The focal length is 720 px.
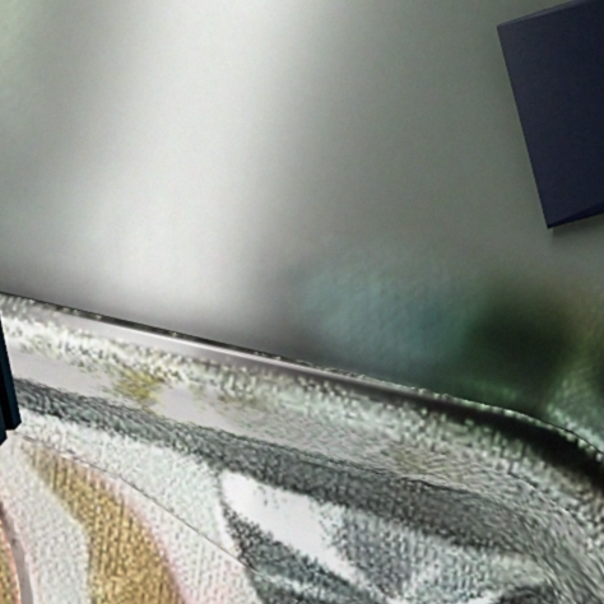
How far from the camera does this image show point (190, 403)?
0.414ft

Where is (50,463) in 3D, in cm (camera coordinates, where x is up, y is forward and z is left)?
(-3.2, 14.7, 5.0)

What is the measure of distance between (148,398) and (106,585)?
43mm

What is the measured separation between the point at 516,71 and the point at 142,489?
0.105 meters

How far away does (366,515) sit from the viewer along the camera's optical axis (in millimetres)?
133

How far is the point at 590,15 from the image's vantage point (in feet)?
0.387

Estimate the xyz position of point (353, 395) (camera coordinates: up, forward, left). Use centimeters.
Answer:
(-1.5, 11.4, -0.8)

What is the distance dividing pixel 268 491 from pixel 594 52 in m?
0.097

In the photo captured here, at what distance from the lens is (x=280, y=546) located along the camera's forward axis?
137mm

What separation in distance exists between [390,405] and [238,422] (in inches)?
1.16

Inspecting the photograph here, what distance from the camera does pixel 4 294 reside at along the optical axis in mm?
130

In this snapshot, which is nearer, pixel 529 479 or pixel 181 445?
pixel 529 479

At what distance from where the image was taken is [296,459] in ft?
0.438

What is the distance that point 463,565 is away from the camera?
5.04 inches

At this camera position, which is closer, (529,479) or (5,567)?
(529,479)

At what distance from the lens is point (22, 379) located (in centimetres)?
14.2

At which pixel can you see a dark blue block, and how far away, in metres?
(600, 124), 0.118 metres
